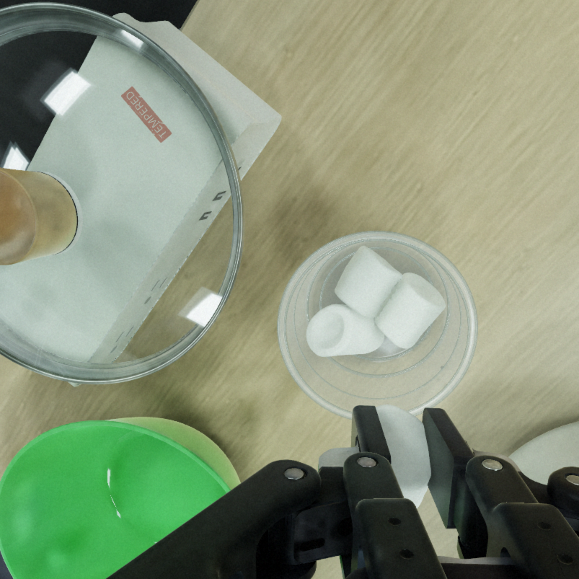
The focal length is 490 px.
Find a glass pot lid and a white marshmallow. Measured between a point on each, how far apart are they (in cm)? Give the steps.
Glass pot lid: pixel (47, 233), depth: about 18.8 cm
White marshmallow: pixel (338, 336), depth: about 25.9 cm
Gap in the image plane: about 12.2 cm
Depth gap = 25.9 - 18.8 = 7.1 cm
Total distance = sqrt(gap in the image plane^2 + depth gap^2) = sqrt(12.2^2 + 7.1^2) = 14.1 cm
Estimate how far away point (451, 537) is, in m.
0.322
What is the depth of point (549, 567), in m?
0.080
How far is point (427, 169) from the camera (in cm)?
26.3
